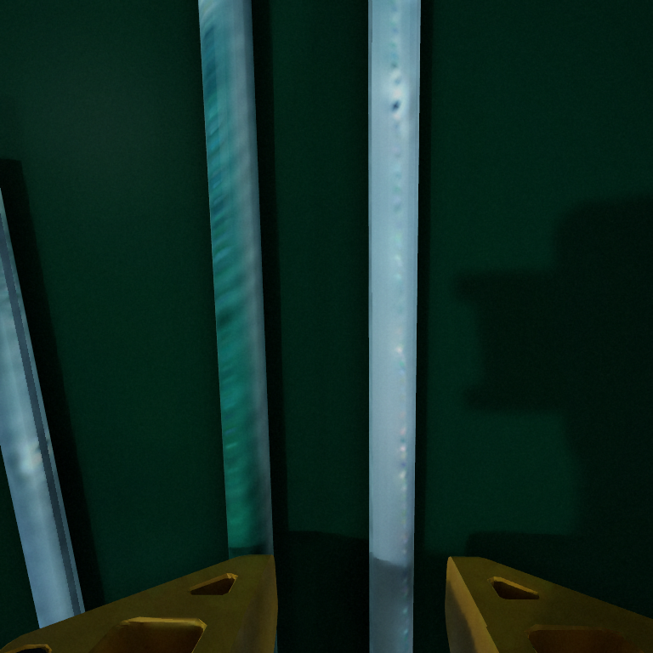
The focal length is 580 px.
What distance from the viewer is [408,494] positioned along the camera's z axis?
0.297ft

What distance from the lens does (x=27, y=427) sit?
92 millimetres

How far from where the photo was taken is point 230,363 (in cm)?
8.8

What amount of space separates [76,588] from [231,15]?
0.10 metres

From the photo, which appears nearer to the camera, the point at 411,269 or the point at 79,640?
the point at 79,640

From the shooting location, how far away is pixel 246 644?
7.2 centimetres

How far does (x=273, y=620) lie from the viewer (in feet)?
0.30

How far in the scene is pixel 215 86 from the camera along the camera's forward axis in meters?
0.08

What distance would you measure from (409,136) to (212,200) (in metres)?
0.03

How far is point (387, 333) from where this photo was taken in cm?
8.6

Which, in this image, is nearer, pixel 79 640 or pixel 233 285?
pixel 79 640

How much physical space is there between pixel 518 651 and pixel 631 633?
1.4 centimetres

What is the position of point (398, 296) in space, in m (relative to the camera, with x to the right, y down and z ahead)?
(0.011, -0.004, 0.084)

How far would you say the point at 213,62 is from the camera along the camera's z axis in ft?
0.27

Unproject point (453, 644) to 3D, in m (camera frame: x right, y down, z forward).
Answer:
(0.019, 0.048, 0.087)
